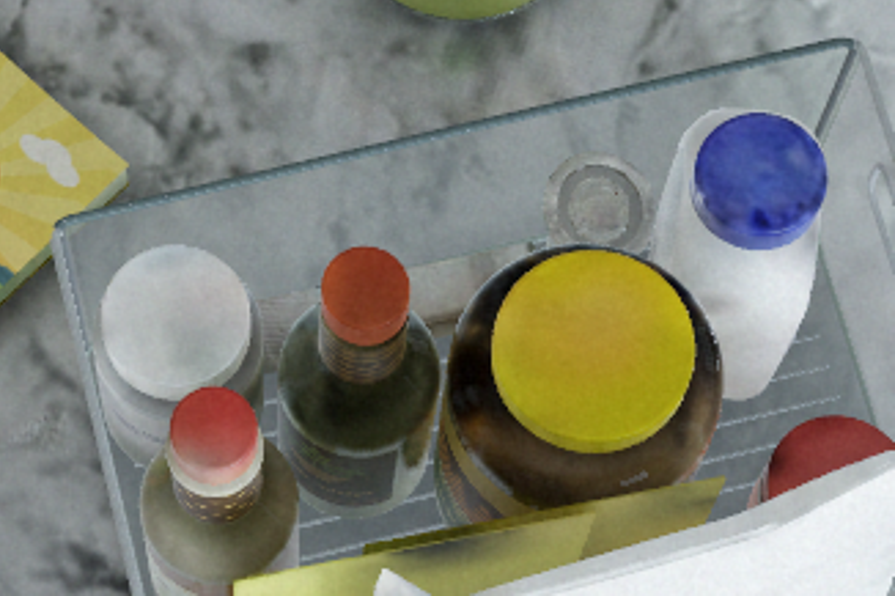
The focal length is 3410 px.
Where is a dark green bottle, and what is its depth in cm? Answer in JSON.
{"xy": [372, 407], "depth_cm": 99.5}
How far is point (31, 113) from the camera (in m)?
1.138
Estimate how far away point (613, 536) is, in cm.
99.0
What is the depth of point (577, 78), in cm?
115.7
